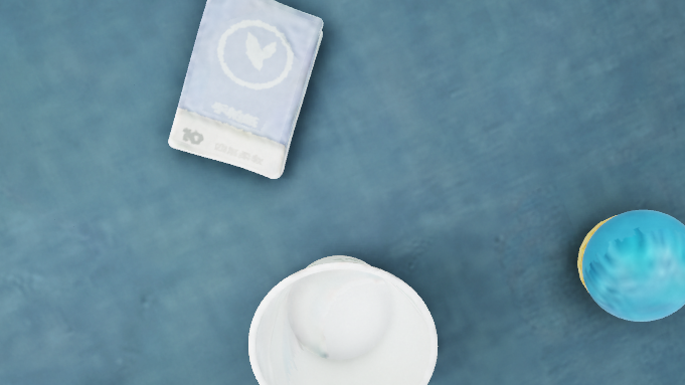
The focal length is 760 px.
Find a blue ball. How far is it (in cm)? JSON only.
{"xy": [635, 273], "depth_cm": 32.8}
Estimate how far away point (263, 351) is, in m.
0.319
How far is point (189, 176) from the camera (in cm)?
37.3
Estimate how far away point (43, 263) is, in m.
0.379
